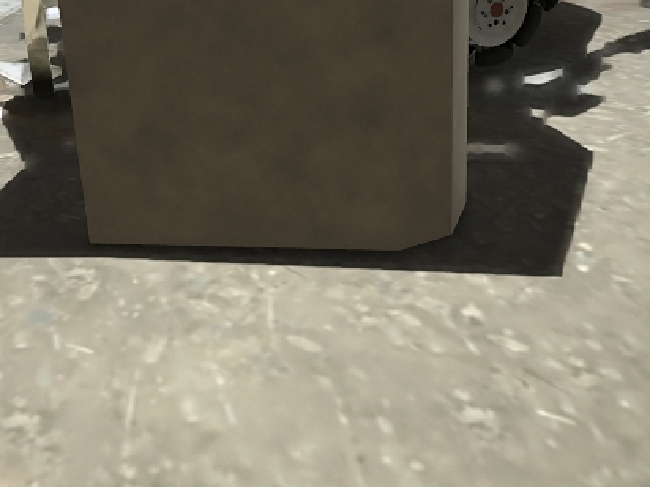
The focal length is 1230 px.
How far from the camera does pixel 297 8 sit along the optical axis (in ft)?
4.63

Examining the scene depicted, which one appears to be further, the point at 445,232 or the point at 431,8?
the point at 445,232

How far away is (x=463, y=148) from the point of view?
5.221 ft

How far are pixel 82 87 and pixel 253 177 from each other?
23.5 centimetres

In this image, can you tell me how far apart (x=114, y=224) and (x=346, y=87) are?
0.35 meters

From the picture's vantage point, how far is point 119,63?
147.0 centimetres

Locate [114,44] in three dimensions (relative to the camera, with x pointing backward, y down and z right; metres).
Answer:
(-1.460, -0.238, -0.251)

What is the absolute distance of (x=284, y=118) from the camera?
147.3 cm

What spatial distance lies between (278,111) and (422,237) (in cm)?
24.2

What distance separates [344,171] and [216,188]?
162 mm

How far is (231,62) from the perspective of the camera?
4.759 ft

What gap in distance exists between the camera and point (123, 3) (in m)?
1.44

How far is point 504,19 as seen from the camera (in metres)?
2.08

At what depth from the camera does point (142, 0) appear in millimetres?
1432

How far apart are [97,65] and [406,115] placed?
376mm

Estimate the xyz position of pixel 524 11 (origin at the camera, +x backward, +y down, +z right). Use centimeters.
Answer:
(-210.1, -39.2, 33.7)

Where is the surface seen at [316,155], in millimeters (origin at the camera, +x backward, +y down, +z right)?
(-1488, -107, -11)

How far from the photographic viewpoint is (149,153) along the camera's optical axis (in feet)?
4.97

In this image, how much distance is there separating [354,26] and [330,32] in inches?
1.12

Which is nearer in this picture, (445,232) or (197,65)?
(197,65)
